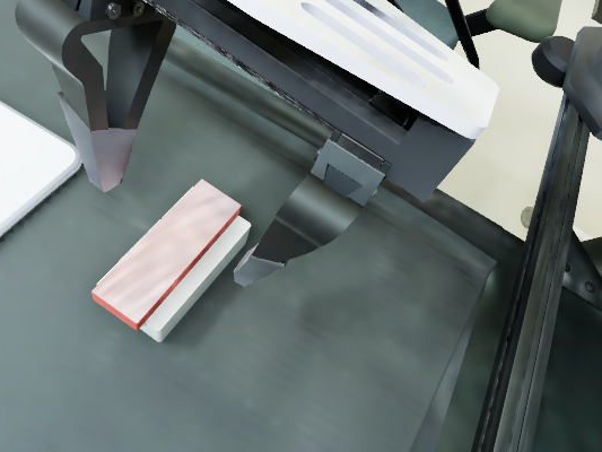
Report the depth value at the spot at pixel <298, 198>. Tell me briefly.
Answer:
128 mm or so.
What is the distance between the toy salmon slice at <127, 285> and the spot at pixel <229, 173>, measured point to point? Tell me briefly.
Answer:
Straight line: 103 mm.
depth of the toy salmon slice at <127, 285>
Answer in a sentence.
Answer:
That's 190 mm.
